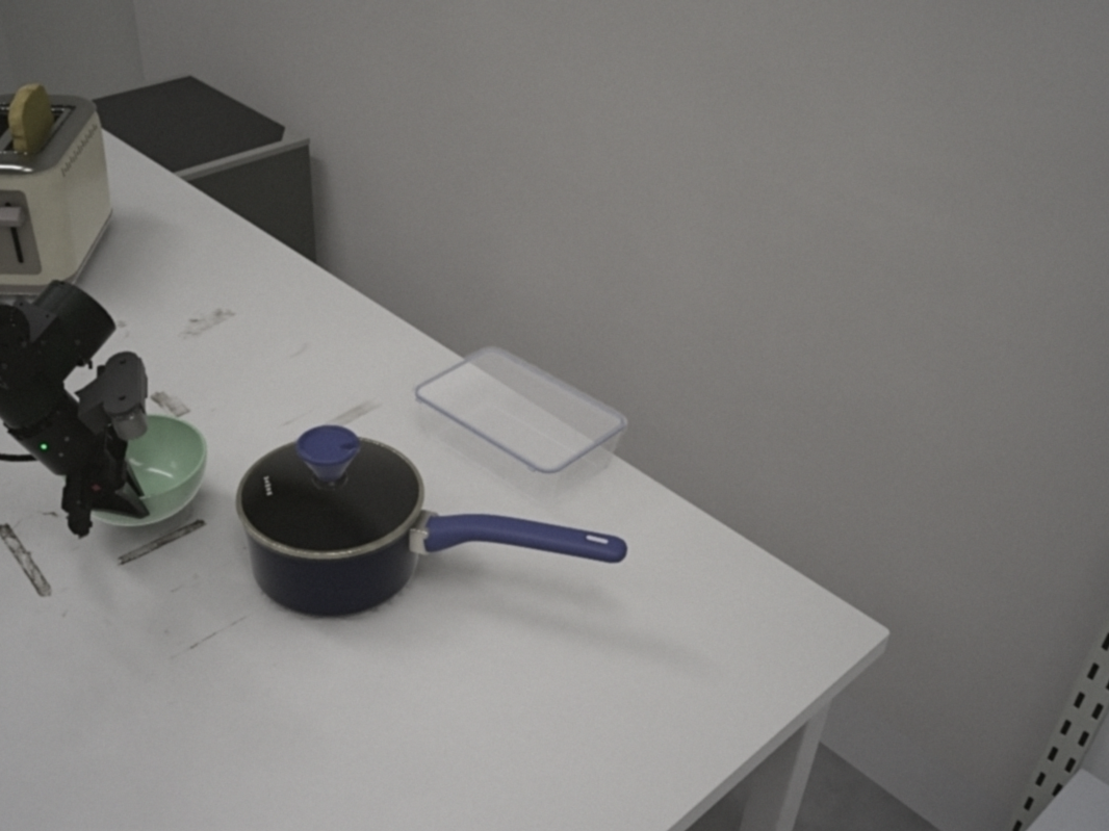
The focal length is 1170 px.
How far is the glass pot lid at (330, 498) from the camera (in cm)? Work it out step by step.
Real size ~ 11.5 cm
Edge pixels: (297, 439), (362, 553)
Apparent size = sqrt((362 - 297)**2 + (553 - 439)**2) = 131 px
Distance from the camera = focal length * real size / apparent size = 1170 * 11.5 / 131 = 102.7 cm
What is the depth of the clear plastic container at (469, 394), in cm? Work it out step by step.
Real size ~ 20.7 cm
Edge pixels: (435, 372), (601, 471)
Apparent size = sqrt((601 - 435)**2 + (471 - 372)**2) = 193 px
Distance from the camera = focal length * real size / apparent size = 1170 * 20.7 / 193 = 125.5 cm
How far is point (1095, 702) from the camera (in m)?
1.368
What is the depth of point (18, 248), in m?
1.423
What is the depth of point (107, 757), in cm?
92.2
